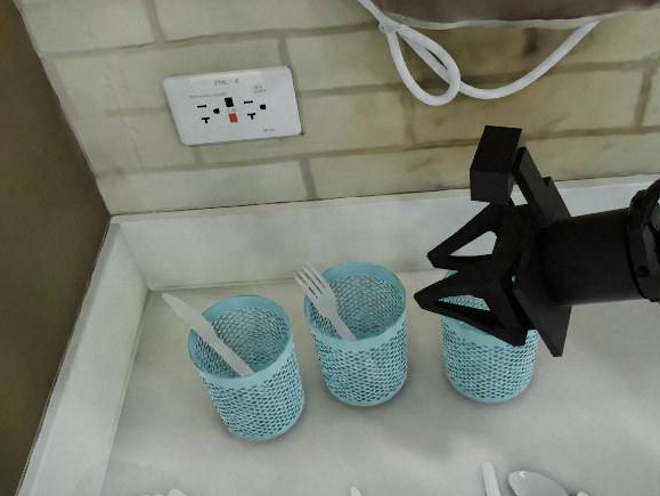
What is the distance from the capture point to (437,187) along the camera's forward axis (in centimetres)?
73.8

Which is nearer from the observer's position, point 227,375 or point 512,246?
point 512,246

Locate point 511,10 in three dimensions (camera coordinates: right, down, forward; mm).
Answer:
(112, -147, 445)

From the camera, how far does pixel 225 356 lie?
668 mm

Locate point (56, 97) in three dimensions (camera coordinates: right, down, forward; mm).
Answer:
(-252, -139, 666)

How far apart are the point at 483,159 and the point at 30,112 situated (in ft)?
1.324

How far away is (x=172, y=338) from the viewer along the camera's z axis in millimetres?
784

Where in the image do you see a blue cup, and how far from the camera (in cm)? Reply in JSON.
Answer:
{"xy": [226, 393], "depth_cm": 62.4}

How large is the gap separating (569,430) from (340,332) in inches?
8.80

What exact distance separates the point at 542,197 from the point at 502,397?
0.294m

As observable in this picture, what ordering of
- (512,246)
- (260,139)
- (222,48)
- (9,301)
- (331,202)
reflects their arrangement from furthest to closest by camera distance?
(331,202) > (260,139) > (222,48) > (9,301) > (512,246)

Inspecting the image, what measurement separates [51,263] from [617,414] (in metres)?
0.523

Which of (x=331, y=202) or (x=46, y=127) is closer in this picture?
(x=46, y=127)

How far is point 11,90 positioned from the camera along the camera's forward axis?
1.935ft

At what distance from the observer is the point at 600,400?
67.0 cm

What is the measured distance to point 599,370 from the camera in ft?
2.273

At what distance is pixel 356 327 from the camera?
0.763m

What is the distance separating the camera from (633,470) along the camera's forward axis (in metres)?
0.621
